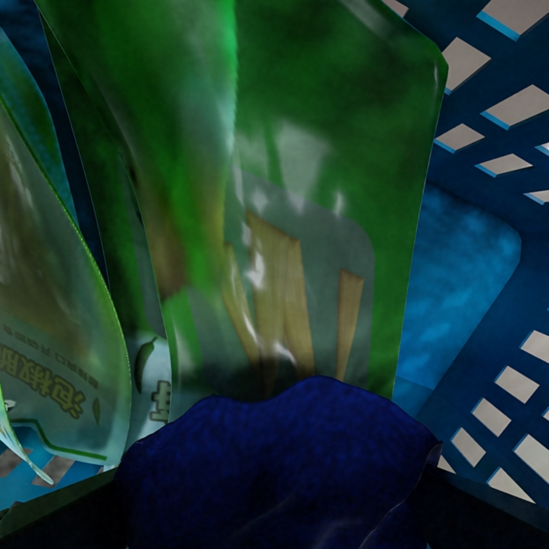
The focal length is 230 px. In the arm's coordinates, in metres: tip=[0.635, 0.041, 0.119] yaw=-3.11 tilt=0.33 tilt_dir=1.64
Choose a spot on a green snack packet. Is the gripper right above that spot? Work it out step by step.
Green snack packet: pixel (5, 434)
Spot straight below the gripper: (278, 399)
Error right in the picture ≈ -0.118 m
Error up in the picture ≈ -0.010 m
Picture right, in the arm's axes = (cos(yaw), sin(yaw)) = (cos(-3.11), sin(-3.11)) = (-1.000, -0.032)
Picture up, in the arm's axes = (-sin(yaw), cos(yaw)) = (0.032, -1.000)
Move = error right × picture right + error up × picture up = -0.118 × (-1.000, -0.032) + (-0.010) × (0.032, -1.000) = (0.118, 0.014) m
Target = tip + move = (0.635, 0.041) + (0.118, 0.014) = (0.753, 0.055) m
Distance to move = √(0.118² + 0.014²) = 0.119 m
Lined up (within 0.02 m)? 0.119 ≥ 0.02, so no
